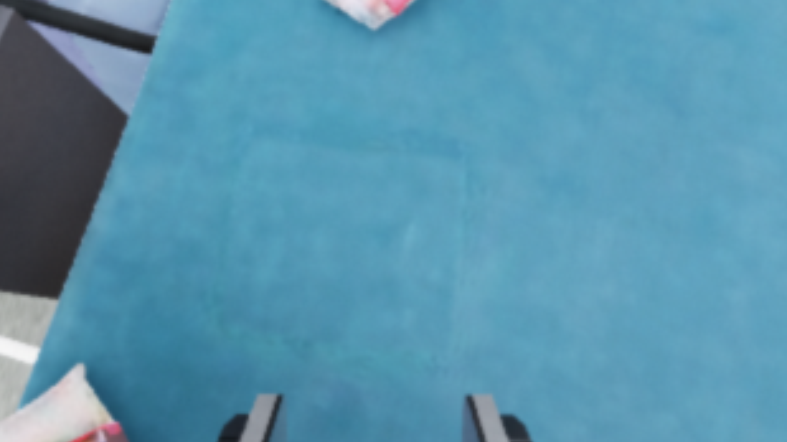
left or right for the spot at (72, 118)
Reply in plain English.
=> To reach the spot at (72, 118), the hand has to go left.
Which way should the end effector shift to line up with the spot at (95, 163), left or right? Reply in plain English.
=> With the gripper as reference, the spot at (95, 163) sits to the left.
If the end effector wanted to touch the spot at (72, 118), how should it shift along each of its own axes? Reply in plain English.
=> In the end effector's own frame, reaching the spot at (72, 118) takes a move of 189 mm left, 56 mm up and 253 mm forward.
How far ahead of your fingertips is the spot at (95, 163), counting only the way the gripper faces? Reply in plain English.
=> The forward distance from the fingertips along the approach axis to the spot at (95, 163) is 289 mm.
